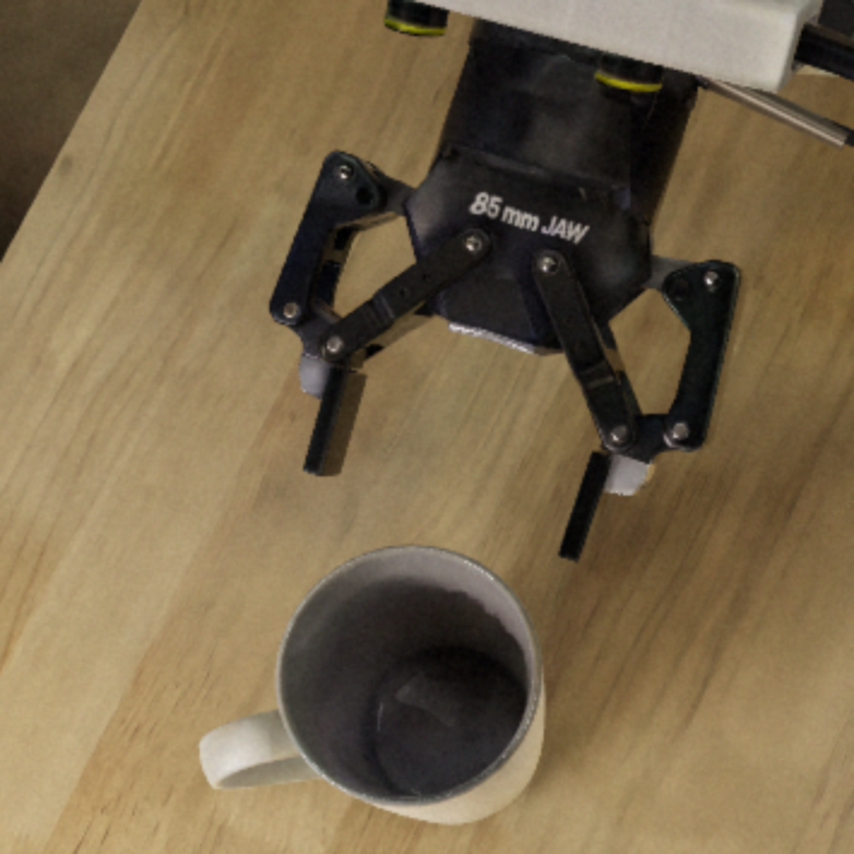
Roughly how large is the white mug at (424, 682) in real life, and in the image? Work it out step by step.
Real size ≈ 8.5 cm
Endpoints: (277, 659), (543, 701)
Apparent size = √((543 − 277)² + (701 − 659)²) = 269 px
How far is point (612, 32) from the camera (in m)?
0.47
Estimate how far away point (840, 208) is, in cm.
69.3
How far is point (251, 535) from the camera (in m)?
0.71
